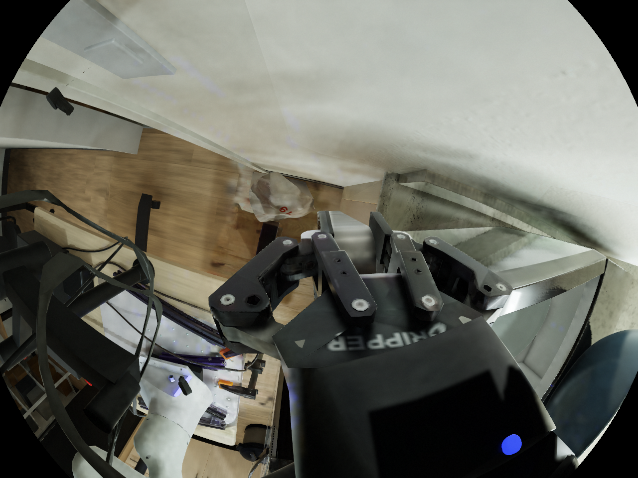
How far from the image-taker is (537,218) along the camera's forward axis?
31.0cm

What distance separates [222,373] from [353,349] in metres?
0.597

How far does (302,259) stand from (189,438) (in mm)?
537

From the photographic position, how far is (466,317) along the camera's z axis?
79 millimetres

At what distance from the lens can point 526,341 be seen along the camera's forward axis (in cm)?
42.7

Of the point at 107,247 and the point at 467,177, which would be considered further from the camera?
the point at 107,247

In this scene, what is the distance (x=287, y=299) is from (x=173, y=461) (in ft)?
3.657

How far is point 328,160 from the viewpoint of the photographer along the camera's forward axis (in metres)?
0.439

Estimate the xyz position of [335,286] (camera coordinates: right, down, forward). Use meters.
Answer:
(0.006, 0.017, 0.084)

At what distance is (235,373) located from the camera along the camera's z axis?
1.664ft

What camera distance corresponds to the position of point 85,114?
616mm

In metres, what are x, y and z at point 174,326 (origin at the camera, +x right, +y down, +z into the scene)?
(-0.349, 0.213, 0.475)

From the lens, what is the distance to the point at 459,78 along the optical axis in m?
0.080

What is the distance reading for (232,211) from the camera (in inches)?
48.81

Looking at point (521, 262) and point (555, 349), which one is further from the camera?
point (555, 349)

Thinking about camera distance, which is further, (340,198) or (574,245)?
(340,198)

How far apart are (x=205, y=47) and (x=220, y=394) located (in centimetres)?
71.9
